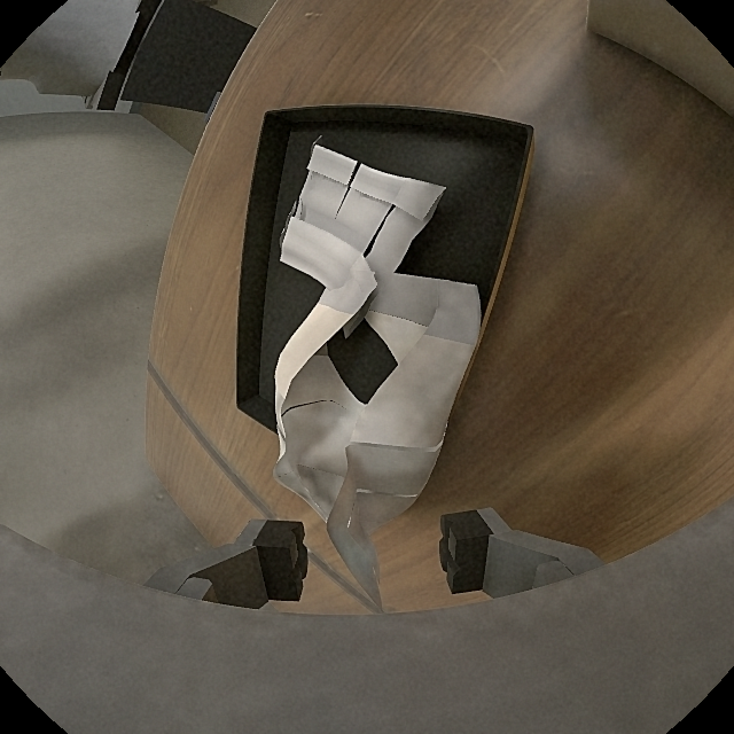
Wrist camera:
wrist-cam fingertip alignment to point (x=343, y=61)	Left: 1.3 cm, up: 19.2 cm
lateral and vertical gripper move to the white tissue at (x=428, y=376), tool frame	Right: 1.6 cm, up: 4.7 cm
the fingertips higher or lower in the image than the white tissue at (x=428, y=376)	Lower
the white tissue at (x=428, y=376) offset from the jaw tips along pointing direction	0.6 cm
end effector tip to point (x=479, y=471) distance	7.6 cm
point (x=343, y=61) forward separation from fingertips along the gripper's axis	2.4 cm
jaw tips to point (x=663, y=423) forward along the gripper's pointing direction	0.7 cm
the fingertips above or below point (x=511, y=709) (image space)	Above
